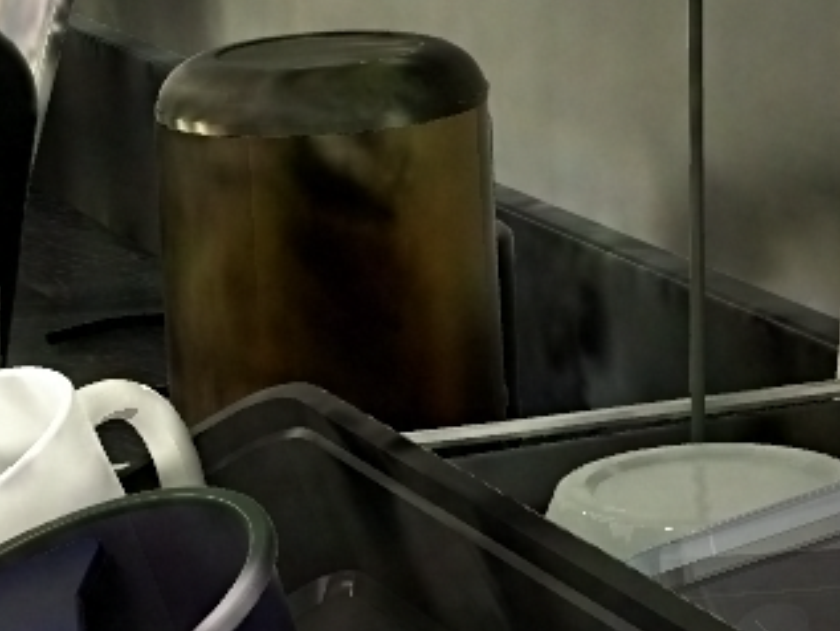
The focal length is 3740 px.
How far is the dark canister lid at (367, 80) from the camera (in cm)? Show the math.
Real span: about 9.6 cm
Edge pixels: (159, 93), (481, 73)
Span in the image = sqrt((481 - 159)^2 + (93 - 73)^2) = 323 px
Depth = focal length * real span / span in the image = 3740 * 9.6 / 323 = 111.2 cm
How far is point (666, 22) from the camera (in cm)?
130.8
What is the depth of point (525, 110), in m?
1.439
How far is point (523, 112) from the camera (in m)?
1.441
